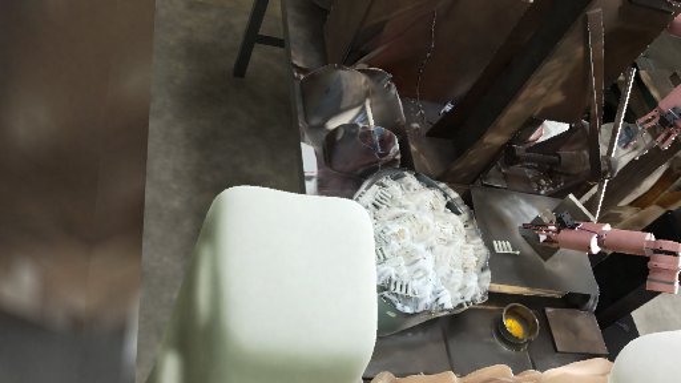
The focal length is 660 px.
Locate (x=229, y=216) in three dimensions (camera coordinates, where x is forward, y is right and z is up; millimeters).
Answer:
(970, -164, -36)

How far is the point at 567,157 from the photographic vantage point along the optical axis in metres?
1.832

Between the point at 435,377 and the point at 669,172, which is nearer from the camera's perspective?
the point at 435,377

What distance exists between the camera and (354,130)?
171.6 centimetres

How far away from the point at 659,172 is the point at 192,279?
238.5cm

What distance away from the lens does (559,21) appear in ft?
4.746

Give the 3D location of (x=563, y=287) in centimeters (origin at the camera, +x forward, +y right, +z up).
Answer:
(165.0, 55.9, -24.2)

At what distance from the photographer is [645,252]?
4.397 feet

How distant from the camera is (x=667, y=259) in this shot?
1295 millimetres

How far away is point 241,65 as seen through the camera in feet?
9.101

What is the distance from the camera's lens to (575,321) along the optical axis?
5.627 feet

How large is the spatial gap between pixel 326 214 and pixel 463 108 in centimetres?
82.8

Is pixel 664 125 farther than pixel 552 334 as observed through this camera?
No

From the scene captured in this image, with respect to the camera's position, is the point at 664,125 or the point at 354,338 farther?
the point at 664,125

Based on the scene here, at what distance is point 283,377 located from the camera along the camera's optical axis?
2.984ft

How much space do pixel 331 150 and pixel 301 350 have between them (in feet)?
2.935

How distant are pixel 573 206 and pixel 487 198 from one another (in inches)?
8.75
